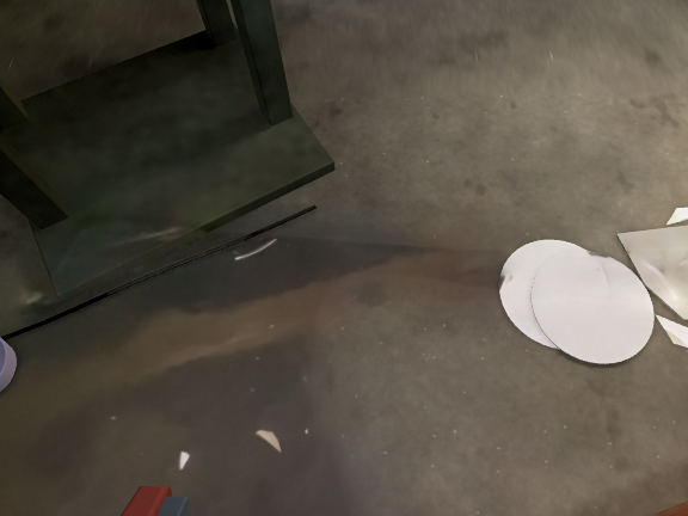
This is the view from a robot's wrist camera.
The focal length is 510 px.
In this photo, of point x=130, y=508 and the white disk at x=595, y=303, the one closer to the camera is point x=130, y=508.
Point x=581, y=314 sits 82.4 cm from the camera.
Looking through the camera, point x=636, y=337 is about 80.2 cm away.
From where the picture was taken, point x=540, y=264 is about 87.4 cm away.
